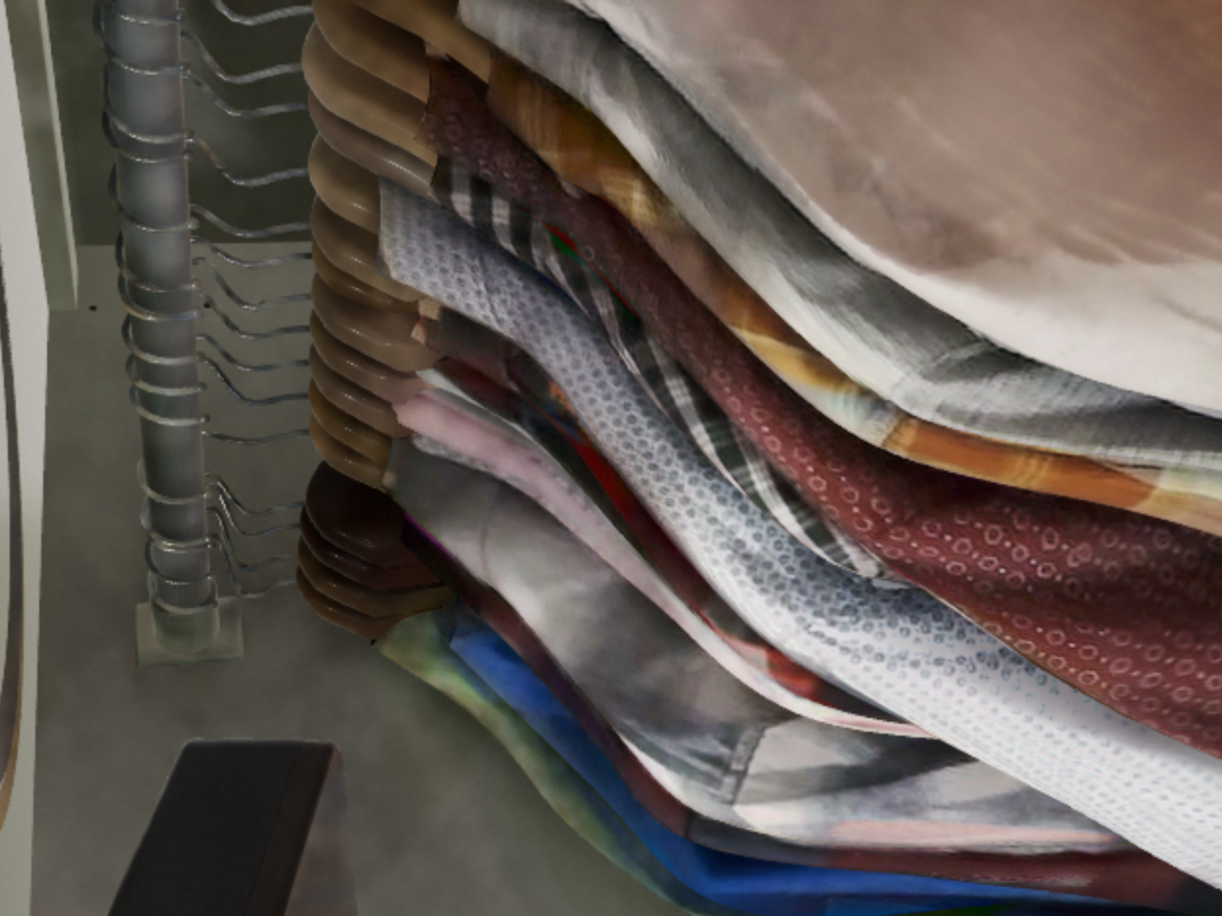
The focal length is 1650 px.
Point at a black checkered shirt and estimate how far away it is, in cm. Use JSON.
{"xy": [709, 426], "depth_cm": 52.9}
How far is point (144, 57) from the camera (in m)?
0.563
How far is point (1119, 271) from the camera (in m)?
0.437
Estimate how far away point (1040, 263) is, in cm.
44.2
